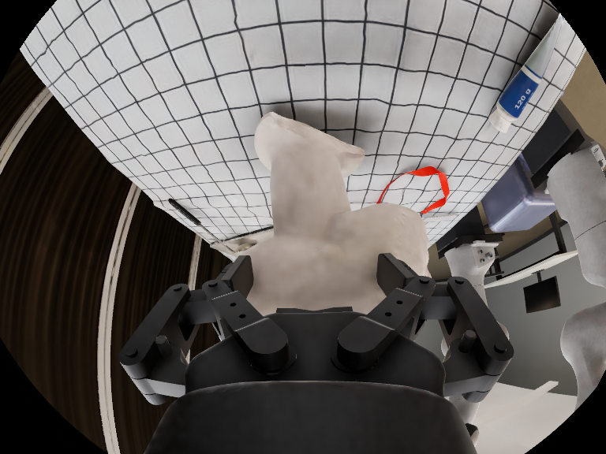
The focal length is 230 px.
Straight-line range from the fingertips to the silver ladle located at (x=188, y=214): 38.9 cm.
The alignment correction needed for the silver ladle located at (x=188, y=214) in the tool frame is 26.6 cm to the left and 3.2 cm down.
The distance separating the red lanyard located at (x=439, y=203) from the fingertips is 39.2 cm.
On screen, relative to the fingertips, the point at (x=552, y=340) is lower.
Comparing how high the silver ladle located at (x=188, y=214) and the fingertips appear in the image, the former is higher.
